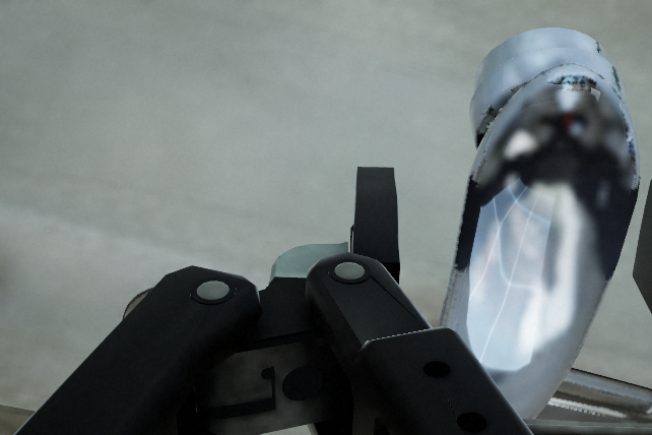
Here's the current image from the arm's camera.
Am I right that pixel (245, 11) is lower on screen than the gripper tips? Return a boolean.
False
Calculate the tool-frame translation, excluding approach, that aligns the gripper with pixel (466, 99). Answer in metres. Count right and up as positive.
(0.024, -0.077)
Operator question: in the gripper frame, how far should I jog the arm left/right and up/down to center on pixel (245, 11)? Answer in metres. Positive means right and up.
(-0.091, -0.031)
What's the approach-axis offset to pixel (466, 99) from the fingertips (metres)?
0.295
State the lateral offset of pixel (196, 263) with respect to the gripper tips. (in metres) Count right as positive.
-0.098
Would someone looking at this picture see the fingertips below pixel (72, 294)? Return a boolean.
False
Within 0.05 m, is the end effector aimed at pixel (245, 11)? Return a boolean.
False
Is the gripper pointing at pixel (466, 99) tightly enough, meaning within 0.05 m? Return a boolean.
False
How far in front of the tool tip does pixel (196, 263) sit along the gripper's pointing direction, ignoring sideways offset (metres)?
0.157
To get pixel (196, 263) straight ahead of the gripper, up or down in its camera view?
down
